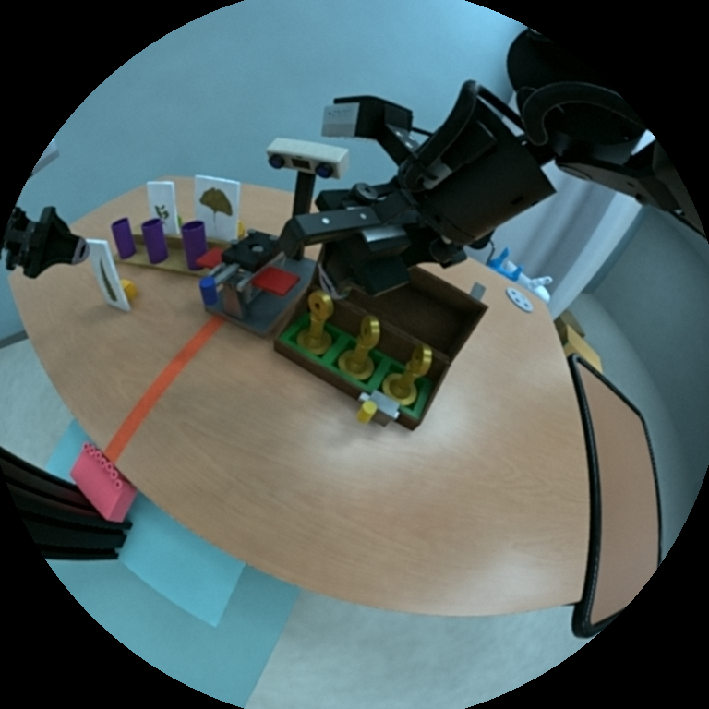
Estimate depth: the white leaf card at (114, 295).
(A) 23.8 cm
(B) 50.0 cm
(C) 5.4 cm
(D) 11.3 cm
(A) 23.8 cm
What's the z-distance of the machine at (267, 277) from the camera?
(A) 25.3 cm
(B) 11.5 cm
(A) 25.3 cm
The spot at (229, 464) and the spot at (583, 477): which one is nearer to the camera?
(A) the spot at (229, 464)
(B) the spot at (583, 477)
(A) the spot at (229, 464)
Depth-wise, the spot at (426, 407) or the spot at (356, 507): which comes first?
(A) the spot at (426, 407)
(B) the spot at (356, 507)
(B) the spot at (356, 507)
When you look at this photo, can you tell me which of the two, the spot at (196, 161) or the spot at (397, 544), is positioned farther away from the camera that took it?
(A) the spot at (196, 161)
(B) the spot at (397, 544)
(A) the spot at (196, 161)
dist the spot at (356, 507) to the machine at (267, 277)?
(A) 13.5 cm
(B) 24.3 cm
(B) 24.3 cm
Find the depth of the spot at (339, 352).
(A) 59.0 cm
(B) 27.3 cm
(B) 27.3 cm
